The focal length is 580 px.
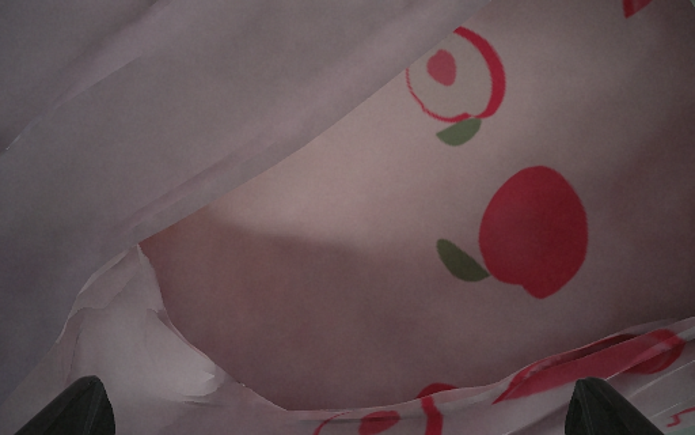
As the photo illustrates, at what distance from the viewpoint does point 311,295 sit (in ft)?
0.775

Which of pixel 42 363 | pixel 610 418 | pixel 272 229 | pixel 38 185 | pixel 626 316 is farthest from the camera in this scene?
pixel 272 229

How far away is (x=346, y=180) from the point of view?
0.742 ft

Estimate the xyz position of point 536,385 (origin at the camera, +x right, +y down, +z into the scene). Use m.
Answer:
(0.053, 0.047, 0.165)

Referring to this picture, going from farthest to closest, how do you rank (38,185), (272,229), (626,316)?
(272,229)
(626,316)
(38,185)

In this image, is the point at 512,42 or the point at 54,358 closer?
the point at 54,358

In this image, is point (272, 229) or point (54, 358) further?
point (272, 229)

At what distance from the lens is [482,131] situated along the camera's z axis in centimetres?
22.1

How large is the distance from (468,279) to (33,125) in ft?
0.629

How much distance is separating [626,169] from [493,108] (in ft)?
0.176

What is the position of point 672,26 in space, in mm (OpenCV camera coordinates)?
(117, -69, 211)

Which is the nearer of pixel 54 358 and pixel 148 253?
pixel 54 358

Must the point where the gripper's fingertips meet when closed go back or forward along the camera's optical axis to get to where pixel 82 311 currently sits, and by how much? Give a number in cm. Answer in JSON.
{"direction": "forward", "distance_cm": 4.9}

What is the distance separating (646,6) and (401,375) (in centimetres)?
16.6

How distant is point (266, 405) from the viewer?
0.623 feet

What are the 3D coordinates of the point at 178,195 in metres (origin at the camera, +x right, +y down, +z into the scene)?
(-0.019, -0.002, 0.065)

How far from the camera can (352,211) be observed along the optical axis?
9.00 inches

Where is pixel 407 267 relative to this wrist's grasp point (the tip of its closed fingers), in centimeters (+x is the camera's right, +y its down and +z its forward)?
(2.5, -1.6, 12.0)

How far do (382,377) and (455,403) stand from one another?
63mm

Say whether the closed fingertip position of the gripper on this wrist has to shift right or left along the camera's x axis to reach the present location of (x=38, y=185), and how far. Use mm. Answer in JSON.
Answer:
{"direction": "left", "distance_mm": 31}

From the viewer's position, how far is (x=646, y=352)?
155 mm

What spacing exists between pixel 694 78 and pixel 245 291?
18.7 cm

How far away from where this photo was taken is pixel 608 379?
0.525ft

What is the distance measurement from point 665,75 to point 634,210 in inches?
1.99

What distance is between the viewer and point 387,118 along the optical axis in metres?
0.221

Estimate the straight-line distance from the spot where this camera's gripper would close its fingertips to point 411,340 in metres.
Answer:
0.126

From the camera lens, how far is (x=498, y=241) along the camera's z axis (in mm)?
226
